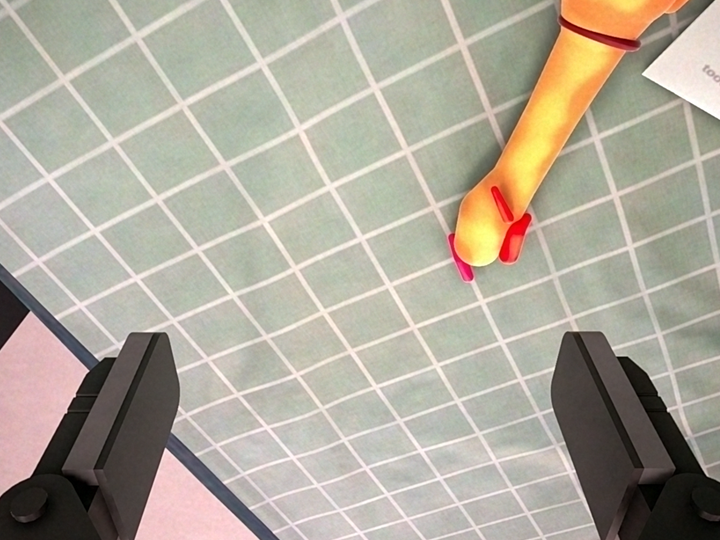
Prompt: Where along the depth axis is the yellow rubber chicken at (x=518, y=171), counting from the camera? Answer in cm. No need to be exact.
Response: 30 centimetres.

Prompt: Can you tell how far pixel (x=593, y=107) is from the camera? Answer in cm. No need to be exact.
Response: 31 centimetres.

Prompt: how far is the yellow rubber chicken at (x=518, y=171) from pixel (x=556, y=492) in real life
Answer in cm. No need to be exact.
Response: 31 centimetres.

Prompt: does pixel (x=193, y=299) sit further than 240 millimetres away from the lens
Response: Yes.

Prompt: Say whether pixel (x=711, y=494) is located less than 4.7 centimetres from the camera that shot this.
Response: No.

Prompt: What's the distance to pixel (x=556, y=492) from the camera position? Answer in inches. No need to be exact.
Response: 19 inches.

